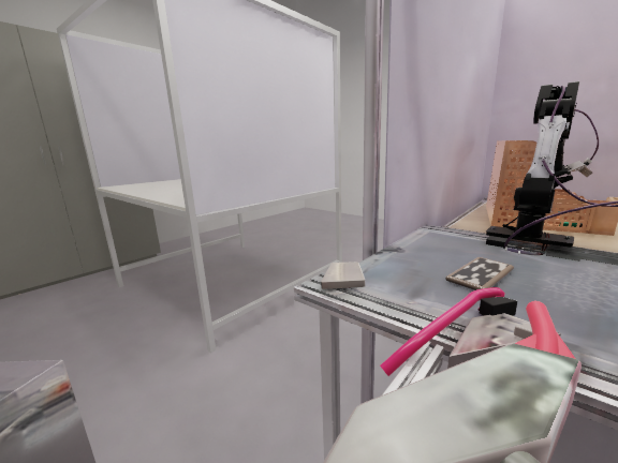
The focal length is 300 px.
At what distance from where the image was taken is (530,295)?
0.512 meters

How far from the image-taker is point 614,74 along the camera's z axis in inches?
43.04

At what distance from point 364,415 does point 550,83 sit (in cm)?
166.6

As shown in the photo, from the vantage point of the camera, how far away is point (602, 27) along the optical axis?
108.9 centimetres

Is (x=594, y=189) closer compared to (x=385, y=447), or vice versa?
(x=385, y=447)

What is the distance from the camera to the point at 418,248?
2.547ft

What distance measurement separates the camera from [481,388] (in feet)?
0.608

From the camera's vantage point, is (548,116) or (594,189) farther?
(594,189)

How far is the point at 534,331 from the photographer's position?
260 mm

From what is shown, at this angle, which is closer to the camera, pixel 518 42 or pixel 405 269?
pixel 405 269

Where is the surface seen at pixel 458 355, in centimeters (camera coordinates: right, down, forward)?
(19.4, 15.9, 36.9)

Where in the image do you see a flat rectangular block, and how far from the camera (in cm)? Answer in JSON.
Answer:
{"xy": [346, 274], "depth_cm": 60.3}

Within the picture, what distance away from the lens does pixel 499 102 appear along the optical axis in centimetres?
137.9

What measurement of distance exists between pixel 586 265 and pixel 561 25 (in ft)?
3.859

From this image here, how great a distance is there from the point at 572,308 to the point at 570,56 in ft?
4.267

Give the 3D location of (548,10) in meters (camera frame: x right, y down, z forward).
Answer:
(1.023, -0.937, 1.187)

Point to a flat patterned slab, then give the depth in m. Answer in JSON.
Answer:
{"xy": [479, 273], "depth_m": 0.583}

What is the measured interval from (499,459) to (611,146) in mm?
1606

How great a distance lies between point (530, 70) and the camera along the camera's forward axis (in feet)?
4.172
